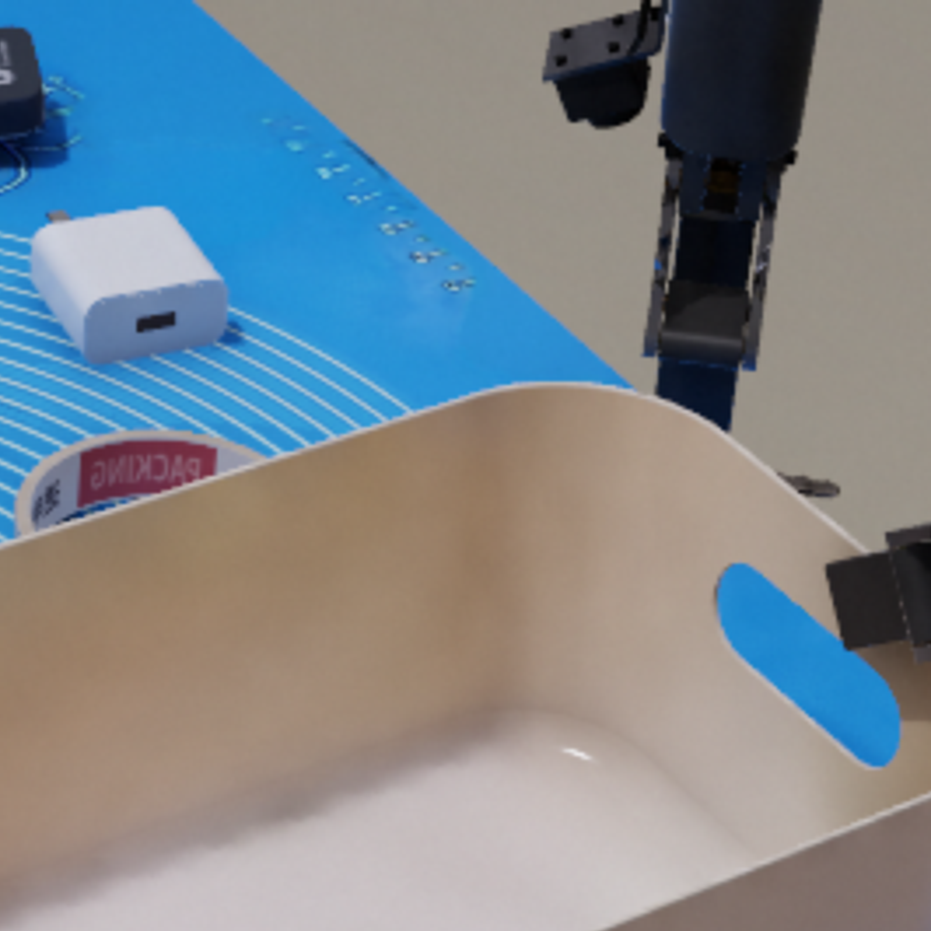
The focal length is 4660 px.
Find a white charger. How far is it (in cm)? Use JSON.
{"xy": [117, 281], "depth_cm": 143.5}
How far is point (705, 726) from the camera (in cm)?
127.2
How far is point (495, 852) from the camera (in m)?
1.27
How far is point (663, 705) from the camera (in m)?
1.28
